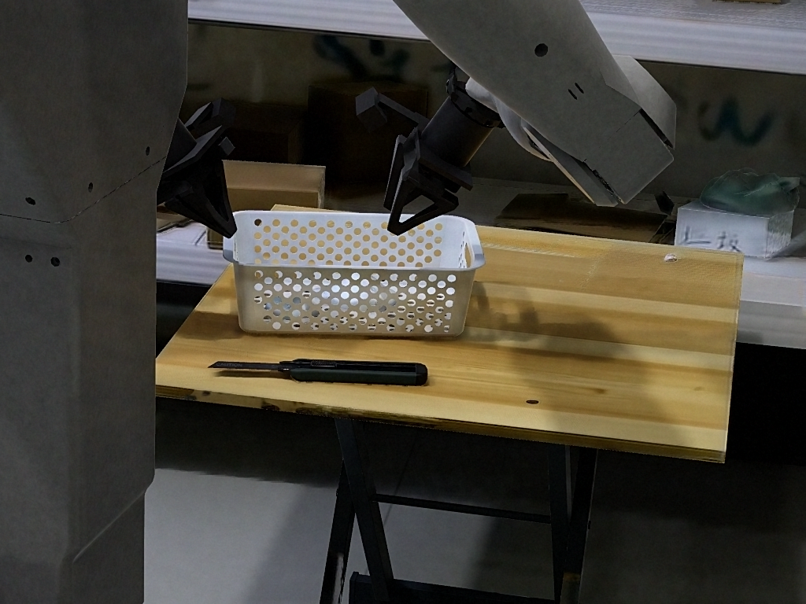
Which one is closer up, the green plastic bag or the white perforated basket? the white perforated basket
